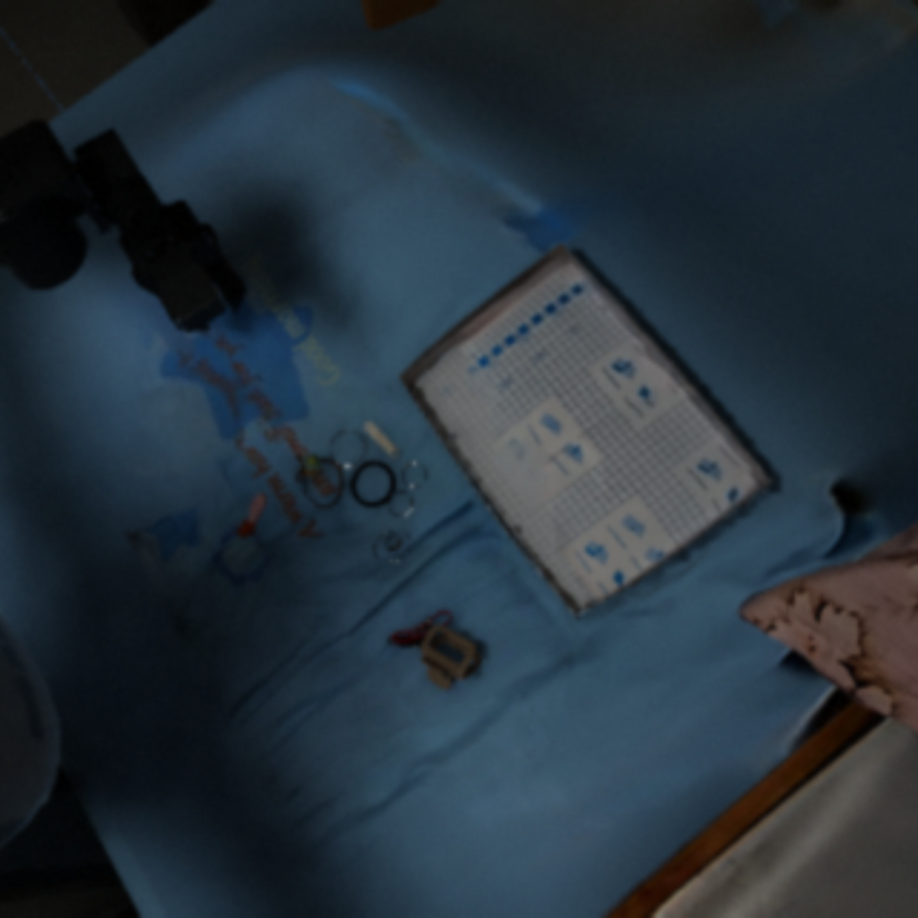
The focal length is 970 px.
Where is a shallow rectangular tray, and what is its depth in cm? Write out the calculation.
Pixel: (592, 477)
Edge pixels: (478, 307), (676, 555)
Size in pixels = √((676 − 478)² + (555 − 307)²) = 317 px
Physical size ≈ 36.0 cm
Depth = focal length × physical size ÷ size in pixels = 970 × 36.0 ÷ 317 = 110.2 cm
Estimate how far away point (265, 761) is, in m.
1.048
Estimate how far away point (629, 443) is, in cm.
106.0
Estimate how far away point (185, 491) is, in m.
1.171
